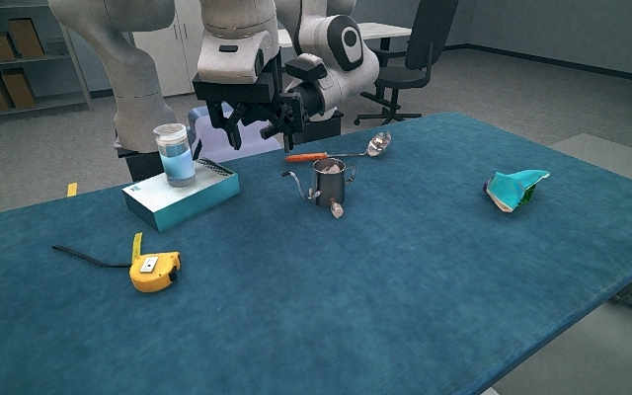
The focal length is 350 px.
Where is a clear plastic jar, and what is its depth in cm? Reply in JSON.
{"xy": [169, 150], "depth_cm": 63.1}
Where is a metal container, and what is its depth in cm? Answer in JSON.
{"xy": [332, 187], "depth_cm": 67.6}
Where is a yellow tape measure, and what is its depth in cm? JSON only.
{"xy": [142, 271], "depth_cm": 50.8}
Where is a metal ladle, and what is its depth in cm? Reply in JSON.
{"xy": [378, 141], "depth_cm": 92.6}
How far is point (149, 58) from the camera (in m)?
0.848
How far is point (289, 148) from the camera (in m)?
0.560
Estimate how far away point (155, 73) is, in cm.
86.9
